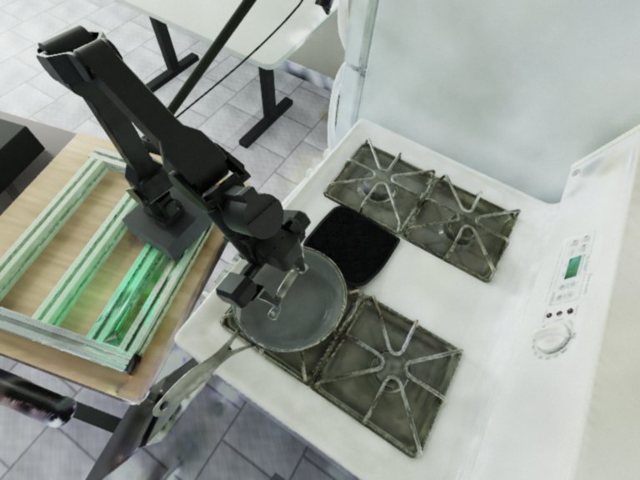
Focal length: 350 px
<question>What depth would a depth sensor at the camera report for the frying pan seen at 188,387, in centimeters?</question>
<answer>54.0 centimeters</answer>
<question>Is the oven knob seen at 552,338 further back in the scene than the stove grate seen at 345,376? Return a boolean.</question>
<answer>false</answer>
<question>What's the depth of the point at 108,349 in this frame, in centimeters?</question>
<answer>73.8 centimeters</answer>
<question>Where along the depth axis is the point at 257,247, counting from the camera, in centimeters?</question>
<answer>50.9 centimeters</answer>
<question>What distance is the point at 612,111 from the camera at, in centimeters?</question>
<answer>70.0 centimeters</answer>
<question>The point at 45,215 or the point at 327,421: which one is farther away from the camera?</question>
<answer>the point at 45,215</answer>
